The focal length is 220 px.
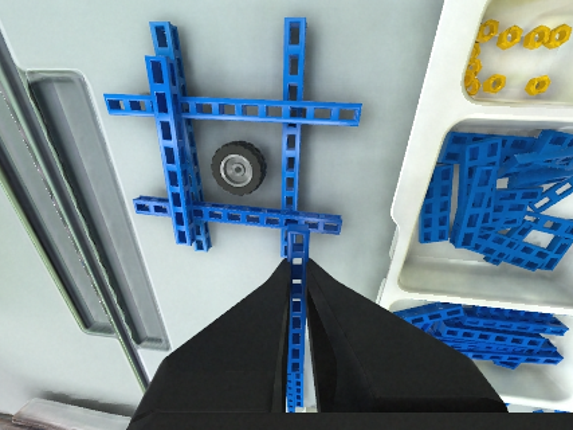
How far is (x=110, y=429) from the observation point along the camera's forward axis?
262 millimetres

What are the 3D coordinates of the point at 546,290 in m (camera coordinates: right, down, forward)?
(0.151, 0.044, 0.127)

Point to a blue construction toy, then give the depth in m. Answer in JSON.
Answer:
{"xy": [494, 243], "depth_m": 0.130}

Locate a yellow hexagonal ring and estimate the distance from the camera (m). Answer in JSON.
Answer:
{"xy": [542, 83], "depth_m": 0.098}

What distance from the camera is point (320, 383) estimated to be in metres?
0.074

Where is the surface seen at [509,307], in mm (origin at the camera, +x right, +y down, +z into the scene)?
(125, 52, 122)

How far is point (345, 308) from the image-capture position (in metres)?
0.053

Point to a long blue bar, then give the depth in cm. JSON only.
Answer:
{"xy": [176, 156], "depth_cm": 11.0}

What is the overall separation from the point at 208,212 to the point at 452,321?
18.8 cm

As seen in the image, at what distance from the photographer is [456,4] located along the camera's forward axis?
0.241 ft

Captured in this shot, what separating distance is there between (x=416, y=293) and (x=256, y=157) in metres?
0.119

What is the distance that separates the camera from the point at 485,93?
103mm

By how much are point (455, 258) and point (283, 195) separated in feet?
0.391

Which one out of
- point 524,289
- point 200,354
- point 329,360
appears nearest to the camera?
point 200,354

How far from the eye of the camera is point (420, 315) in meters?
0.155

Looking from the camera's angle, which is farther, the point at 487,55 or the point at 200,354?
the point at 487,55

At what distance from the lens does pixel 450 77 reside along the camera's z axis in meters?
0.082

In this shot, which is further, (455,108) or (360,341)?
(455,108)

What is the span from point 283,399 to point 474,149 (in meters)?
0.138

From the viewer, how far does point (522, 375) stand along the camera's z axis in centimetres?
16.6
